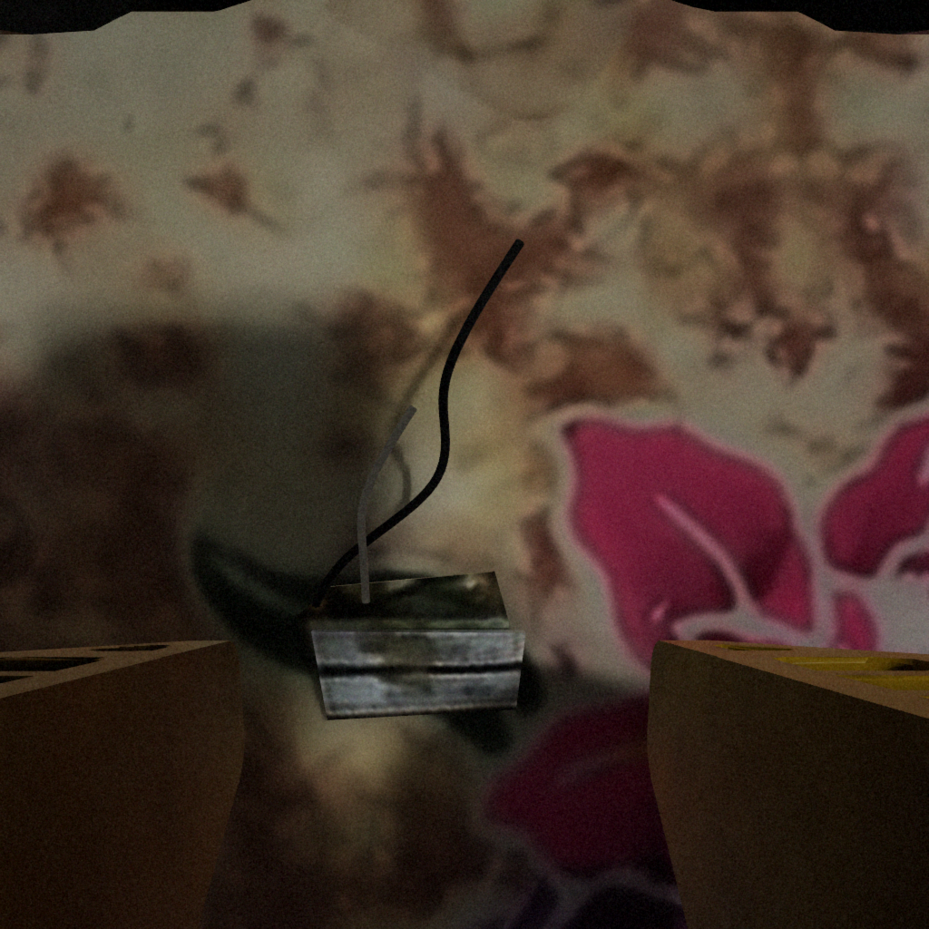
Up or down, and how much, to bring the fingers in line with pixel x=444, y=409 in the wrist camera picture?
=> up 3 centimeters
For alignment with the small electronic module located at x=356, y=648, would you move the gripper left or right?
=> left
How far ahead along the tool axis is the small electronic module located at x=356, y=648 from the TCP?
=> 2 centimeters
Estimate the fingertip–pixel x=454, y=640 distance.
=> 2 centimeters
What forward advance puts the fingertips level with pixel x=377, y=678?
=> 2 centimeters
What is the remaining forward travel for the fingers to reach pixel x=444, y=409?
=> 2 centimeters
